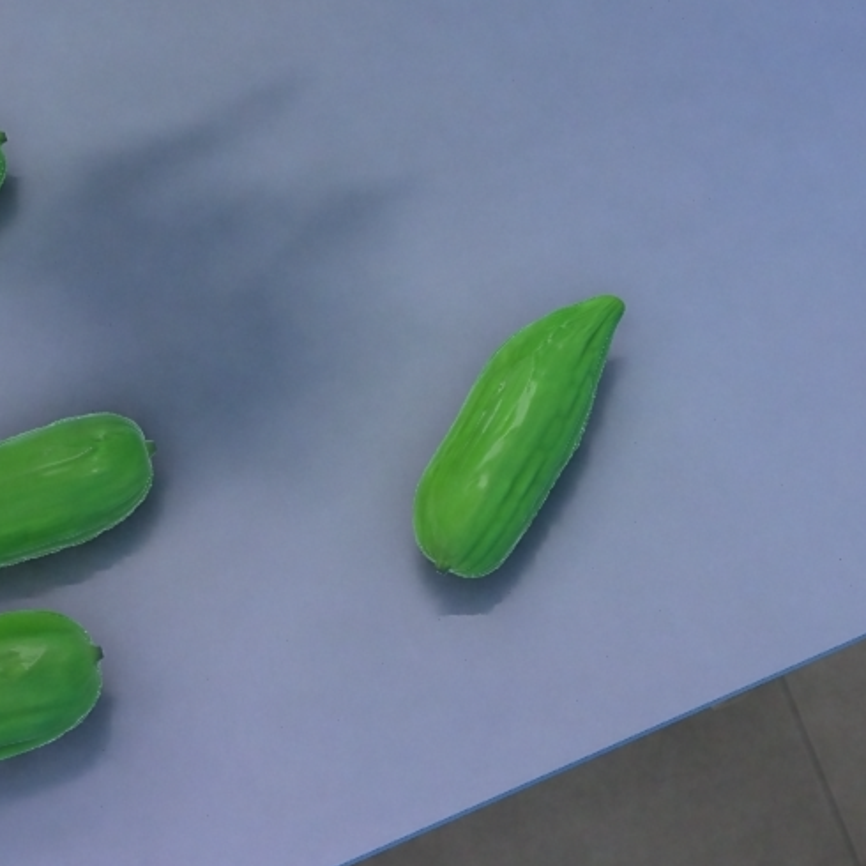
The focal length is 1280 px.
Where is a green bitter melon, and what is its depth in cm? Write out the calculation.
Position in the image: (485, 446)
Edges: (436, 570), (593, 297)
Size in the image = √((593 - 436)² + (570 - 297)²) = 315 px
Real size ≈ 12.9 cm
Depth = focal length × real size / size in the image = 1280 × 12.9 / 315 = 52.4 cm
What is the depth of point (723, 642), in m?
0.512
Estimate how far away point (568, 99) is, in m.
0.606
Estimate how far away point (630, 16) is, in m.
0.623
